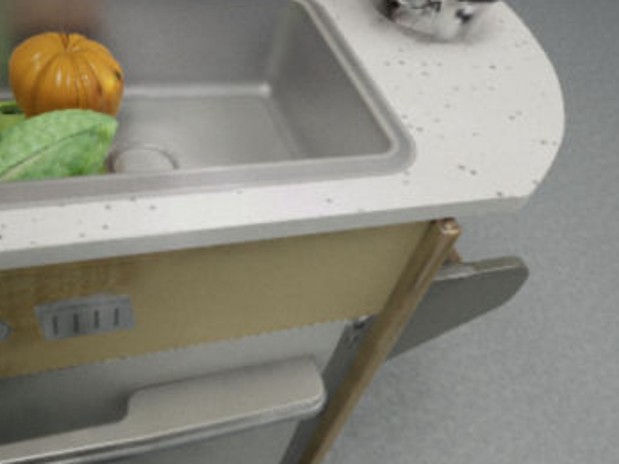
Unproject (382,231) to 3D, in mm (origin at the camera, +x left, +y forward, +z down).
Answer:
(-37, 345, 0)

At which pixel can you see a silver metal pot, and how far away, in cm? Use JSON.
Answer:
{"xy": [398, 8], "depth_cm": 44.3}

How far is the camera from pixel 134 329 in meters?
0.33

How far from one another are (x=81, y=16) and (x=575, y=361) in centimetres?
90.4

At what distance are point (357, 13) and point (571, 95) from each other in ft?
4.37

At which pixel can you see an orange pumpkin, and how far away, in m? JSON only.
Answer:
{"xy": [95, 58], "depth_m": 0.375}

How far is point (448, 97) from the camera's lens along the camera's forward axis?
41.2cm

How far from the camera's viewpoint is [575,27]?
6.276 feet

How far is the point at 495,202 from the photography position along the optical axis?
0.36 metres

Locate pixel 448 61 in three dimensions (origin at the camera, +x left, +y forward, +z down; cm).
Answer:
(-9.0, 44.3, -10.9)

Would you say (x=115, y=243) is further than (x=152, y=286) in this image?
No

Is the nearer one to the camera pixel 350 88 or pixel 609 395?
pixel 350 88

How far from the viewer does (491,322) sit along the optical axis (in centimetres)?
105.3

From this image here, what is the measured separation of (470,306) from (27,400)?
29.8 cm

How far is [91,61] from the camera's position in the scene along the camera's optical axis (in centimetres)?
37.2

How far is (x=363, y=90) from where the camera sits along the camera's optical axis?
38.9 centimetres

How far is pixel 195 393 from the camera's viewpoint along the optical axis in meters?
0.38

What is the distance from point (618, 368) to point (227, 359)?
865 millimetres

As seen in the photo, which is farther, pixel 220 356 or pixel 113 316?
pixel 220 356
